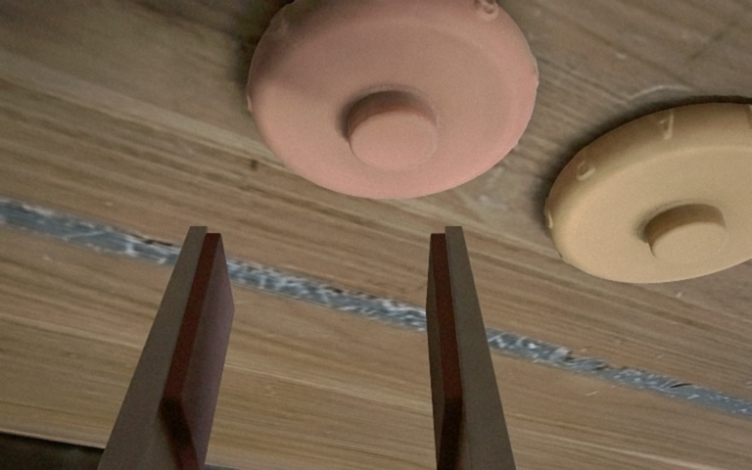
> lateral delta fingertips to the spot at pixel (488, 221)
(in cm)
Around 5.4 cm to the right.
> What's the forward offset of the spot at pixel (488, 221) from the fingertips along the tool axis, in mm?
110 mm along the approach axis.
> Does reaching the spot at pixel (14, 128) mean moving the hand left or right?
Confirmed: left.
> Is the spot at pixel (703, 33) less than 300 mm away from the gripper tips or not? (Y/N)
Y
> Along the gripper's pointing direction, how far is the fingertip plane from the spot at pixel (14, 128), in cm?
The spot at pixel (14, 128): 9.4 cm.
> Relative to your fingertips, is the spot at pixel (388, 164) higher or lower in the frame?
In the frame, the spot at pixel (388, 164) appears higher than the fingertips.
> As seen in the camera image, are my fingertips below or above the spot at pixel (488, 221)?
The fingertips appear below the spot at pixel (488, 221) in the camera image.
